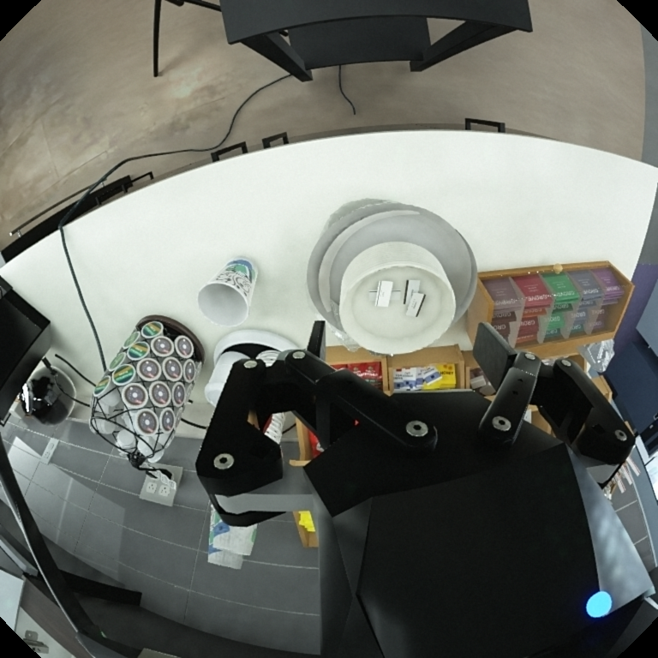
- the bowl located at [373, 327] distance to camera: 41 cm
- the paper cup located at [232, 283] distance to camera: 42 cm
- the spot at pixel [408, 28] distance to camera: 57 cm
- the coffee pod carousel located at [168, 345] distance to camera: 55 cm
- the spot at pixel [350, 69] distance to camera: 87 cm
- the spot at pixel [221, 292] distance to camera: 49 cm
